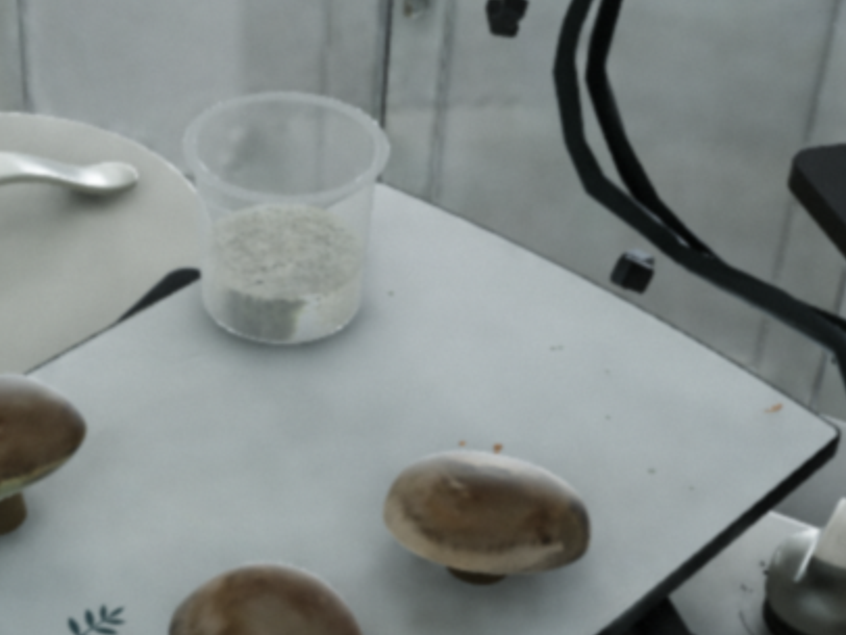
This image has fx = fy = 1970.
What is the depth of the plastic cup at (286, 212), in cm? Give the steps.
Physical span: about 9.1 cm
Opposite edges: (286, 92), (286, 343)
Span in pixels = 343 - 92 = 251 px
Distance from the camera = focal length * physical span / span in pixels = 1970 * 9.1 / 251 = 71.4 cm
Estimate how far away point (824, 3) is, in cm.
173.9
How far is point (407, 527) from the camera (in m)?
0.583
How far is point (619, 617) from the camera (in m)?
0.597
